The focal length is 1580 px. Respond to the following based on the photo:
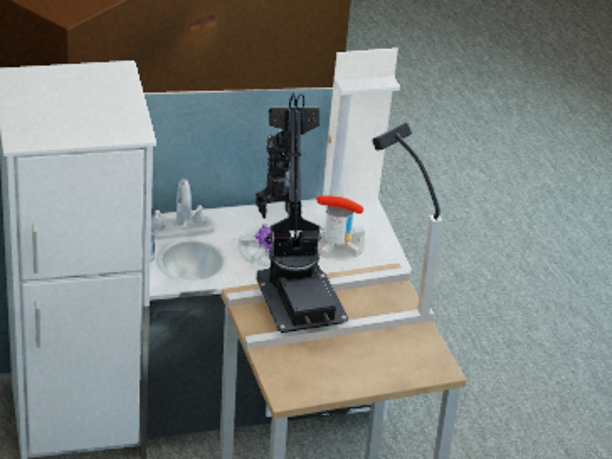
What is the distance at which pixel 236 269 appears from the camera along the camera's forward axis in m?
3.561

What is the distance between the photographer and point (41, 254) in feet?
10.833

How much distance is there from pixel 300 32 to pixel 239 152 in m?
1.188

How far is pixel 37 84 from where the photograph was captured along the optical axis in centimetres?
331.2

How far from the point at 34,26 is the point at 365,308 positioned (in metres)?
1.257

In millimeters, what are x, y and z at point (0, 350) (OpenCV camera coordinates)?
(-754, 299, 3889)

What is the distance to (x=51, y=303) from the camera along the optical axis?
3390 mm

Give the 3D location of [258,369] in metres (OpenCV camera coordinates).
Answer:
(-0.095, 0.276, 3.121)

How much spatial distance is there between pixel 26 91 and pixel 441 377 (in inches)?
41.10

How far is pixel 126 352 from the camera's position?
3.527 m

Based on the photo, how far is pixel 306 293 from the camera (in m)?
3.199

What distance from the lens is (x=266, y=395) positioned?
10.045ft

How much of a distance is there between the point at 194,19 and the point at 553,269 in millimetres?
1225

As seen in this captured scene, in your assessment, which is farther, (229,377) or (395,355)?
(229,377)

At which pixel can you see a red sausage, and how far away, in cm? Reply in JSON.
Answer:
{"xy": [333, 199], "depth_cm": 359.3}

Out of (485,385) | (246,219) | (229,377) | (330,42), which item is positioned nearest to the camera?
(229,377)

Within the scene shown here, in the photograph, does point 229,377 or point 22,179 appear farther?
point 229,377

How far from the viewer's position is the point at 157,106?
355.4 cm
